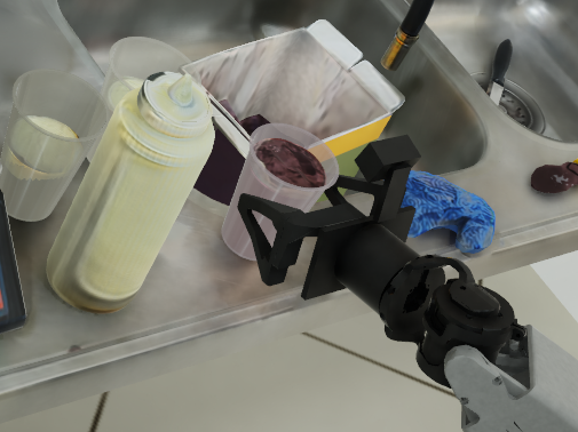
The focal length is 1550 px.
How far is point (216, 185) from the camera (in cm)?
144.3
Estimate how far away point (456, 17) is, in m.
1.998
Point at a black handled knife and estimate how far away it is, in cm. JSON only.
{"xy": [499, 79], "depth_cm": 192.3}
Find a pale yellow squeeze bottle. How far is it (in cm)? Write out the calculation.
Pixel: (145, 204)
Edges: (80, 184), (171, 226)
Size in the image = sqrt((171 - 80)**2 + (226 - 184)**2) = 100 px
Actual size ~ 7.5 cm
Depth = focal length * actual size / size in the image = 1550 * 7.5 / 100 = 116.2 cm
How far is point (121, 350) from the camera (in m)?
1.178
